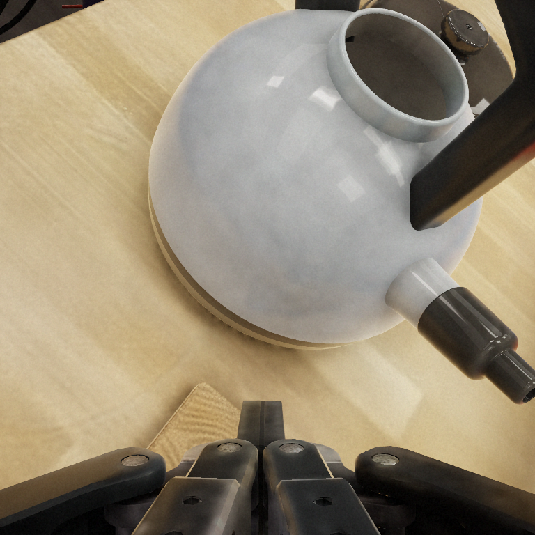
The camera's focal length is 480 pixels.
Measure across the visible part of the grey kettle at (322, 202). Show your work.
Actual size: about 11.4 cm
Endpoints: (148, 202), (482, 202)
Size in the image = 482 - 148 = 334 px
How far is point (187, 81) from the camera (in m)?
0.171
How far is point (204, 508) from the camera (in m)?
0.068
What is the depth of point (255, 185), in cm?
14.6
